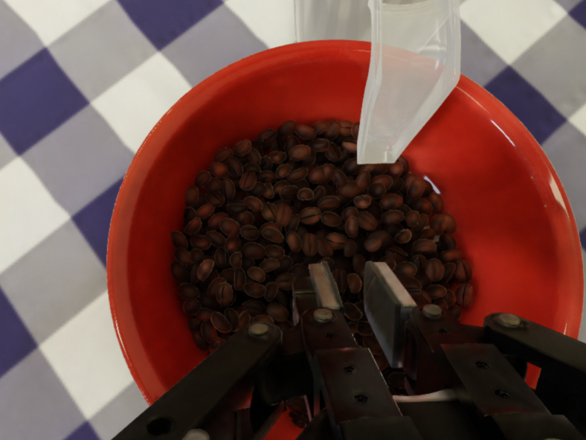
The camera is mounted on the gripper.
Is the distance from the camera to pixel (288,295) greater than the distance to pixel (152,156)? Write 1 for yes and 0 for no.
=> 1
Give me the depth of pixel (418,267).
=> 19.5 centimeters
Please report the distance between the lens and pixel (296,58).
=> 17.2 centimeters
Looking at this photo, would you say pixel (517,24) is nearer to the camera than pixel (526,289)? Write 1 for yes and 0 for no.
=> 0
